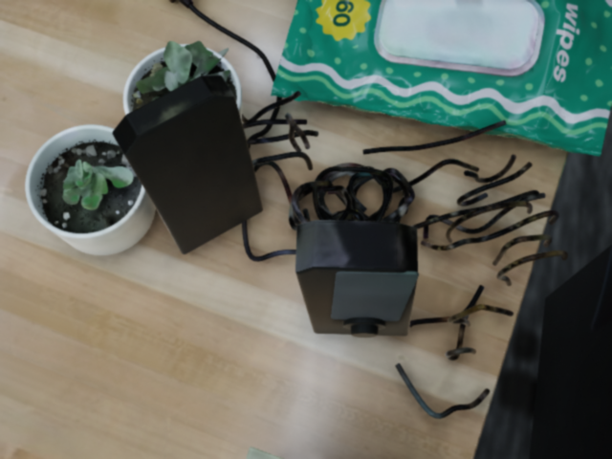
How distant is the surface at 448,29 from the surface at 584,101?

4.4 inches

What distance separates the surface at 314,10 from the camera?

24.1 inches

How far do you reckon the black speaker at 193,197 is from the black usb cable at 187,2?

8.0 inches

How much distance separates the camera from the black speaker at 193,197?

19.9 inches

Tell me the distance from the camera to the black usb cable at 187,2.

24.8 inches

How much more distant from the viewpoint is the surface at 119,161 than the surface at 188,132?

4.6 inches

